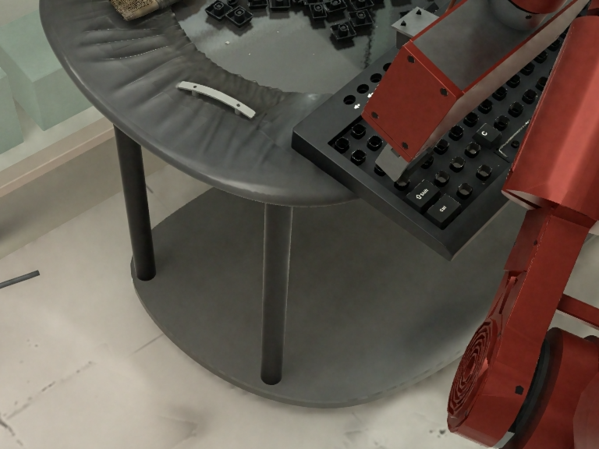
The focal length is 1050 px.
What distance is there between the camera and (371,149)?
79.8 centimetres

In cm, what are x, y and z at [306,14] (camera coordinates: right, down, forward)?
(0.6, -18.2, 90.4)

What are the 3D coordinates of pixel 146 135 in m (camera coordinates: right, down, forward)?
(-0.119, -0.069, 0.812)

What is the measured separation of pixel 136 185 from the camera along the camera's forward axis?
106.8 cm

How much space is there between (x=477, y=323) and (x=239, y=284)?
0.278 meters

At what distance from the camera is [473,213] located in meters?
0.765

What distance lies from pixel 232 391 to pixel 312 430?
0.101 m

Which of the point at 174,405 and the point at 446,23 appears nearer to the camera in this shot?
the point at 446,23

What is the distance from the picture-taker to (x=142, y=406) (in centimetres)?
115.9

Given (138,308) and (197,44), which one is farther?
(138,308)

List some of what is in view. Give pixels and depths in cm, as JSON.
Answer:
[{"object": "grey metal bar", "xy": [226, 98], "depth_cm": 82.4}, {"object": "black keycap", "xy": [423, 193], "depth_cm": 76.9}]

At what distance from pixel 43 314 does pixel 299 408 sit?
1.054 feet

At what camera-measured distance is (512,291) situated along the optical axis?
0.479 meters

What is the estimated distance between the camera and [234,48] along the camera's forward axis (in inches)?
34.45

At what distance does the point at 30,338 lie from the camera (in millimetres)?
1203

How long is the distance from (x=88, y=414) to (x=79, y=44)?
45.9 cm

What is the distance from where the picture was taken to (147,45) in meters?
0.870

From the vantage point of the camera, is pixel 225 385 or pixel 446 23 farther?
pixel 225 385
